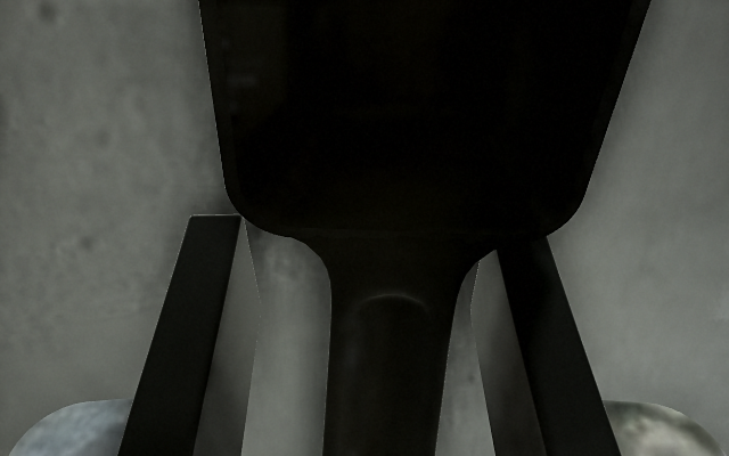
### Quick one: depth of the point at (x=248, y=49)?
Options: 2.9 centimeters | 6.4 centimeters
6.4 centimeters

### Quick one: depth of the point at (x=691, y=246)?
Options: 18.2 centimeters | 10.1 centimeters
10.1 centimeters

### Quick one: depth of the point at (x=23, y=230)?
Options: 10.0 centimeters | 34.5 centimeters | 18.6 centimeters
10.0 centimeters

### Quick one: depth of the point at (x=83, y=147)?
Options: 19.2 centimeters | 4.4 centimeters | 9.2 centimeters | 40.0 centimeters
9.2 centimeters

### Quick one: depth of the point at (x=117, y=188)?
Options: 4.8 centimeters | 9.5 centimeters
9.5 centimeters

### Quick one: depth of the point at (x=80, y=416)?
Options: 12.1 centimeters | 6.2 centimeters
6.2 centimeters

